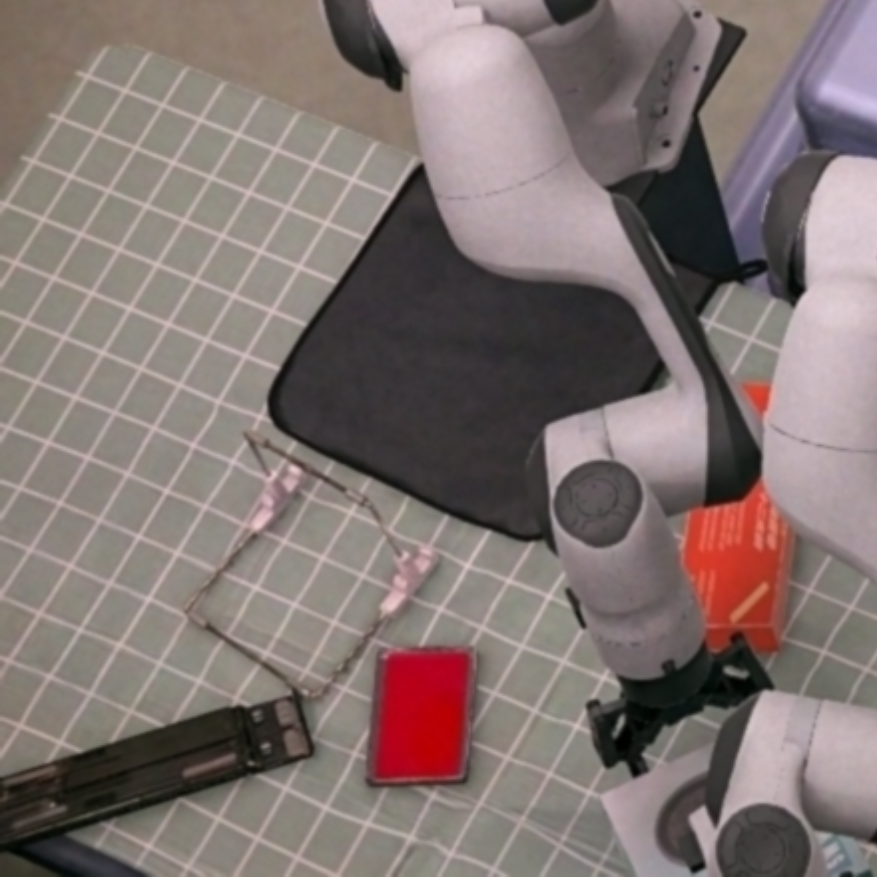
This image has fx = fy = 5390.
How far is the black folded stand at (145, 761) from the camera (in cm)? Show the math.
Actual size: about 6.3 cm
Opposite edges: (137, 733), (159, 804)
Size in the image = sqrt((159 - 137)^2 + (804 - 733)^2) = 74 px
Distance = focal length * actual size / size in the image = 5390 * 6.3 / 74 = 458.9 cm
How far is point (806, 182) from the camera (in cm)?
393.4
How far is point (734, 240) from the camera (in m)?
5.016
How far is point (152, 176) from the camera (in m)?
4.733
